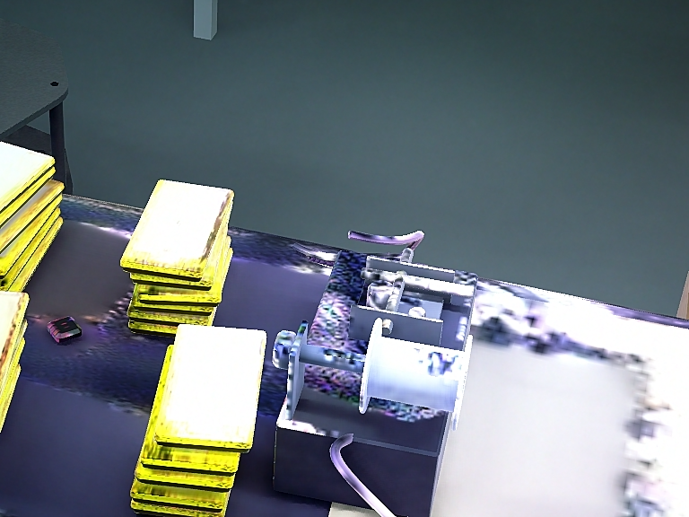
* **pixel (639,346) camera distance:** 1.089 meters.
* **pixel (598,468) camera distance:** 0.976 meters.
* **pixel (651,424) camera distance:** 1.018 meters.
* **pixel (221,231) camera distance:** 1.072 meters.
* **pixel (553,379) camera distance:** 1.050 meters.
